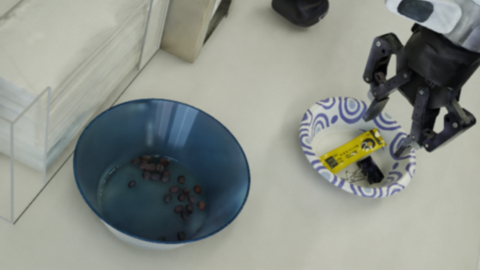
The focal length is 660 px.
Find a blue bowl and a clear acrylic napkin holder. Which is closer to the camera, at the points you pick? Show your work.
Blue bowl: at (111, 172), depth ≈ 70.5 cm
Clear acrylic napkin holder: at (16, 162), depth ≈ 57.2 cm
Depths: 57.2 < 70.5
Closer to the camera: clear acrylic napkin holder
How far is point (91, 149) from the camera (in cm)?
66.4
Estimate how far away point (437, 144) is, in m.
0.69
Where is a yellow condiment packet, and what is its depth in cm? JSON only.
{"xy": [375, 142], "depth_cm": 83.3}
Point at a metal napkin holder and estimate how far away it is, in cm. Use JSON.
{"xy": [183, 41], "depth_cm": 83.1}
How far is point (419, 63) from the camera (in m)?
0.65
